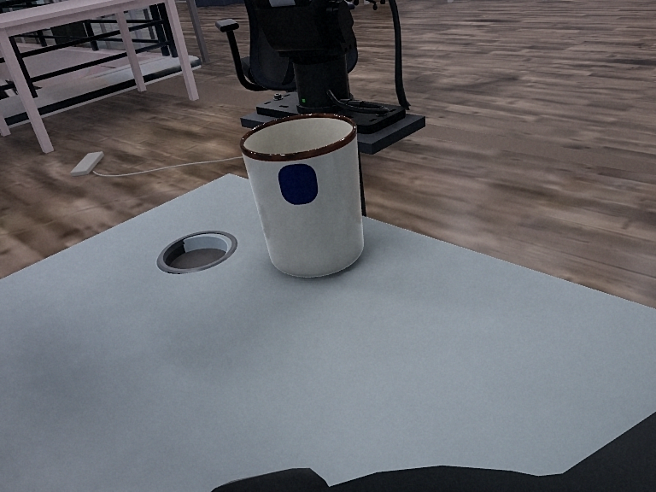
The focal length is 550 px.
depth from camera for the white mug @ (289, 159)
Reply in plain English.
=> From where the picture was taken, the white mug @ (289, 159) is about 32.8 centimeters away.
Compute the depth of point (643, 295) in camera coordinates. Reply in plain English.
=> In camera coordinates, point (643, 295) has a depth of 149.5 centimeters.
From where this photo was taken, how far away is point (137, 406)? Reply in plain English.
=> The depth of point (137, 406) is 29.5 centimeters.
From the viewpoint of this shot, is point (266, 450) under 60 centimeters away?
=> Yes
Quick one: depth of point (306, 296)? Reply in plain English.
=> Relative to the camera, point (306, 296) sits at a depth of 36.2 centimeters.
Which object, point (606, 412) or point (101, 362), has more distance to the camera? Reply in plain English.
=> Measured from the camera, the farther of point (606, 412) and point (101, 362) is point (101, 362).
